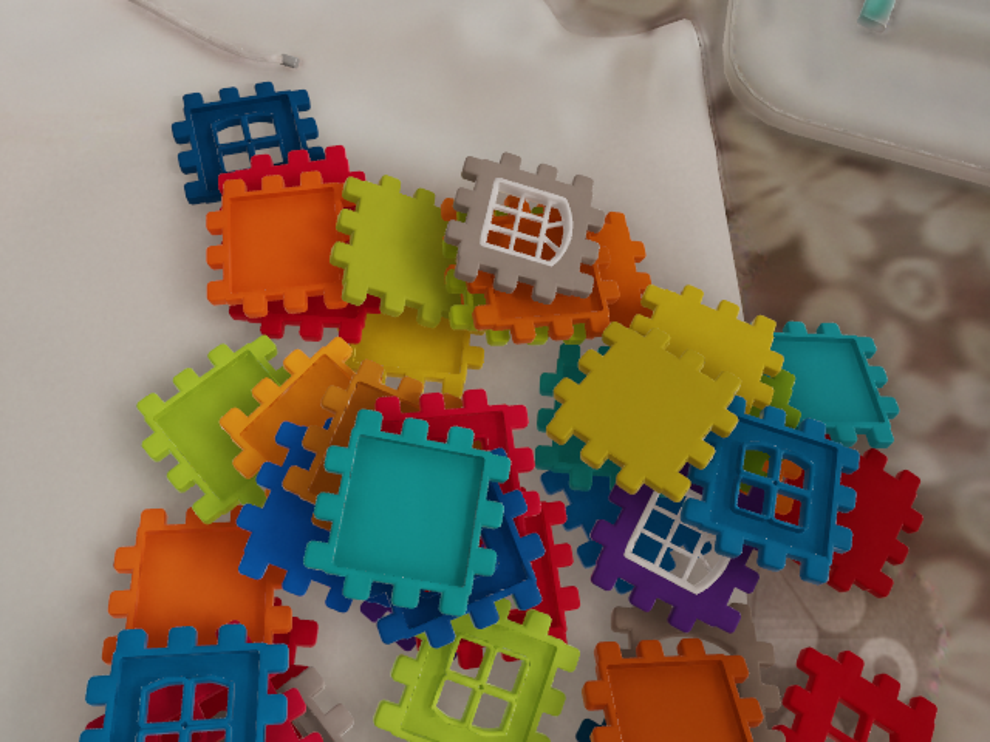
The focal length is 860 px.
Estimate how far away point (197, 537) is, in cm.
28.3
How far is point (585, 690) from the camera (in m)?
0.265
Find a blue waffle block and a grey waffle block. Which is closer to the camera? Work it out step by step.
Blue waffle block: at (211, 155), depth ≈ 33.9 cm
Grey waffle block: at (565, 272), depth ≈ 30.6 cm
Comparison: 30.6 < 33.9
Closer to the camera: grey waffle block
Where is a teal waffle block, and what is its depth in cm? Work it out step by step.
Location: (409, 487)
Edge pixels: (391, 604), (426, 420)
Apparent span = √((426 - 391)² + (604 - 420)²) = 187 px
Actual span ≈ 5.5 cm
Depth = focal length × actual span / apparent span = 860 × 5.5 / 187 = 25.3 cm
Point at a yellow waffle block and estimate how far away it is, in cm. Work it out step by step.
Location: (622, 405)
Edge pixels: (578, 362), (713, 456)
Apparent span = √((713 - 578)² + (456 - 362)²) = 165 px
Actual span ≈ 5.5 cm
Depth = focal length × actual span / apparent span = 860 × 5.5 / 165 = 28.7 cm
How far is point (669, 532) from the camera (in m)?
0.296
